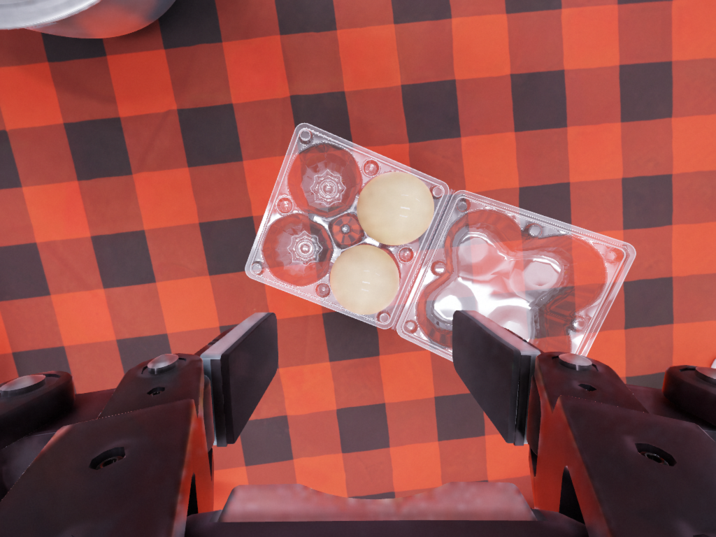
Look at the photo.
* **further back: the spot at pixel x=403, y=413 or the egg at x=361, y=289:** The spot at pixel x=403, y=413
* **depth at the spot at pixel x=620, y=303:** 22.3 centimetres
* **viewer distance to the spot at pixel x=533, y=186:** 21.0 centimetres
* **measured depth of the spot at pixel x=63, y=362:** 21.6 centimetres
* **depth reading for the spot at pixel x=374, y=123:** 20.2 centimetres
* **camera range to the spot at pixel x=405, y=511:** 2.6 centimetres
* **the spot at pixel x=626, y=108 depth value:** 20.6 centimetres
